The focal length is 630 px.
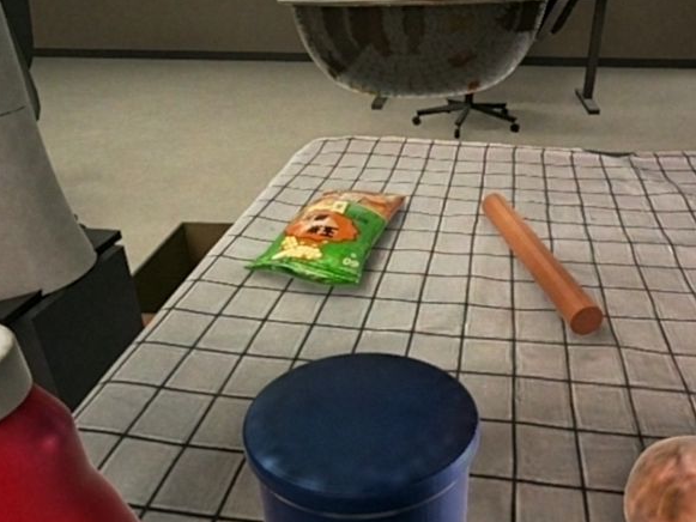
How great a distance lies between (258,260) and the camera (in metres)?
0.56

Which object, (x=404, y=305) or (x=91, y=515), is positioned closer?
(x=91, y=515)

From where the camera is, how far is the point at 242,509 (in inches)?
12.81

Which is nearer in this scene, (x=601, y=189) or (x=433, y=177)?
(x=601, y=189)

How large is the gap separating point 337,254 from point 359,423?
1.378ft

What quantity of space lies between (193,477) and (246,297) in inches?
7.84

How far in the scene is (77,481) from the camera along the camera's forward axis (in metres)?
0.20

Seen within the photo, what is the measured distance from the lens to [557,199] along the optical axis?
70.7 centimetres

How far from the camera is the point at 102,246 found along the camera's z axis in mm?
628

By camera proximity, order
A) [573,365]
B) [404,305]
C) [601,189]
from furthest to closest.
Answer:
[601,189], [404,305], [573,365]

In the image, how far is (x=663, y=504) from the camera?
0.894ft

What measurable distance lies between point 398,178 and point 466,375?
40.8cm

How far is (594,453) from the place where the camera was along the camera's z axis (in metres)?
0.35

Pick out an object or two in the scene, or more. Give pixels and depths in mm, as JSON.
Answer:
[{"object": "snack bag", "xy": [328, 238], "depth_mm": 559}, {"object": "reddish-brown rod", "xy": [508, 223], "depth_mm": 589}, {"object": "metal bowl", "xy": [452, 54], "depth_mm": 273}]

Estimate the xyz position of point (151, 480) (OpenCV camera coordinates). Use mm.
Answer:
(-107, 121, 347)

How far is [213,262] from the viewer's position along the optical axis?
0.58 meters

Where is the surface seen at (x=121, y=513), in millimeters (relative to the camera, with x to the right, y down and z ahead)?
(-77, 86, 217)

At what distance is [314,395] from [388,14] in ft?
0.59
